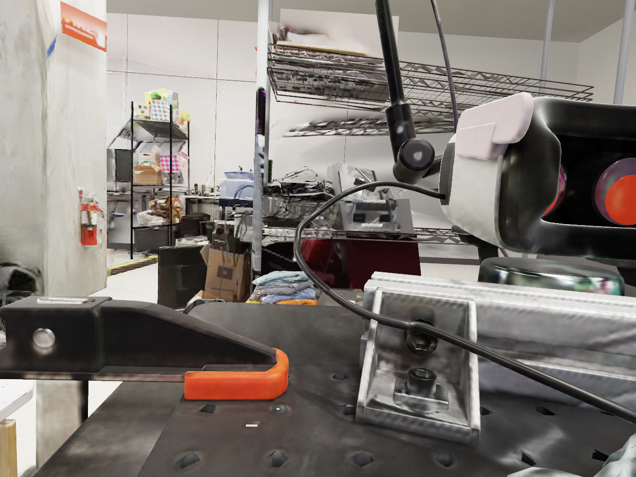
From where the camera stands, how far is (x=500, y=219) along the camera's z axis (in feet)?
0.591

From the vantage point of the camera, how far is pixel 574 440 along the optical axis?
0.394ft

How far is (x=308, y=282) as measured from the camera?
123.5 centimetres

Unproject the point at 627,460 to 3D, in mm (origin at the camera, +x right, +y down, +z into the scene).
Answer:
(75, 54, 87)

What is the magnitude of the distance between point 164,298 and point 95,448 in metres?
2.114

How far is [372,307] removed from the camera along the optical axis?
0.148m

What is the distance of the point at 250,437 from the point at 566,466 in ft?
0.314

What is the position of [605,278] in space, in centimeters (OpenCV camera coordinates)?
(17.3, 2.4, 21.6)

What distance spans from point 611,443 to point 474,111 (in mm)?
160

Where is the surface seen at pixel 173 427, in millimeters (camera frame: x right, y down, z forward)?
(-47, 61, 117)

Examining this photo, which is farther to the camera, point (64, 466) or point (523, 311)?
point (523, 311)

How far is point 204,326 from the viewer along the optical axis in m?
0.142

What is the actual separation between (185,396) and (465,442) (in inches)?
3.84

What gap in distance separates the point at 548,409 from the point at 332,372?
0.085 meters

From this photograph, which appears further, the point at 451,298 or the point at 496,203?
the point at 496,203

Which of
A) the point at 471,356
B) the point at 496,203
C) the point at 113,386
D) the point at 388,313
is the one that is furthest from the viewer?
the point at 113,386

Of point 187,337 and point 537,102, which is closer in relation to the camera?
point 187,337

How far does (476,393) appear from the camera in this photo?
12.1 cm

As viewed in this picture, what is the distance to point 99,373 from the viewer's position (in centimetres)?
13.3

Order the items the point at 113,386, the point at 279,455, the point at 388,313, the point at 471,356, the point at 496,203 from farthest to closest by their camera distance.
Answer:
the point at 113,386 → the point at 496,203 → the point at 388,313 → the point at 471,356 → the point at 279,455

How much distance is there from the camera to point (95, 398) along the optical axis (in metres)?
1.395

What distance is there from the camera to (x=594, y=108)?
215 millimetres

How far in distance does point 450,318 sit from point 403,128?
0.242 meters
